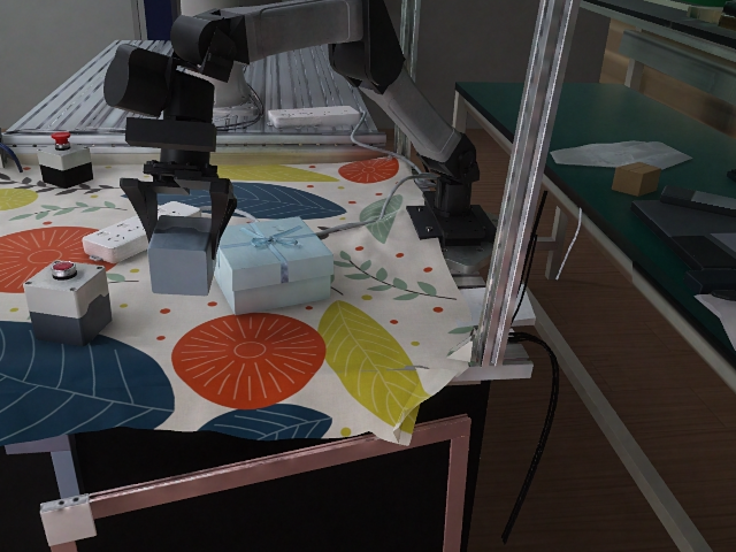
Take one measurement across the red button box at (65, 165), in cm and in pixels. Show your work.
Actual size ≈ 10.9 cm
Endpoints: (59, 132), (70, 187)
Apparent size = √((70 − 59)² + (187 − 132)²) = 56 px
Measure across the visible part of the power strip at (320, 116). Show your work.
Actual size ≈ 21.1 cm
Endpoints: (267, 120), (359, 114)
Apparent size = √((359 − 267)² + (120 − 114)²) = 92 px
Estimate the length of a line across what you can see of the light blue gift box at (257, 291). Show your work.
Actual size ≈ 15.1 cm
Endpoints: (220, 288), (322, 299)
Apparent size = √((322 − 220)² + (299 − 288)²) = 103 px
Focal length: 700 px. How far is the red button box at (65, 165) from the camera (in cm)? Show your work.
Depth = focal length × actual size / apparent size = 700 × 10.9 / 56 = 136.2 cm
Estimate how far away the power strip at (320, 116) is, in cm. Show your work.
Depth = focal length × actual size / apparent size = 700 × 21.1 / 92 = 160.5 cm
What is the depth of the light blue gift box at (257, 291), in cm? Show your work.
Depth = focal length × actual size / apparent size = 700 × 15.1 / 103 = 102.6 cm
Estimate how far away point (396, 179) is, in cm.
149.5
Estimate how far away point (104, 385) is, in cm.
83.4
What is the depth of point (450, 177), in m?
1.201
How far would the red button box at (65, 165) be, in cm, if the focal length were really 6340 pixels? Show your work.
Depth = focal length × actual size / apparent size = 6340 × 10.9 / 56 = 1234.0 cm
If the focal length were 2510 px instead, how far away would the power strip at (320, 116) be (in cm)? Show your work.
Depth = focal length × actual size / apparent size = 2510 × 21.1 / 92 = 575.7 cm
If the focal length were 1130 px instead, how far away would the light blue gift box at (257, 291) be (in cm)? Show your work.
Depth = focal length × actual size / apparent size = 1130 × 15.1 / 103 = 165.7 cm
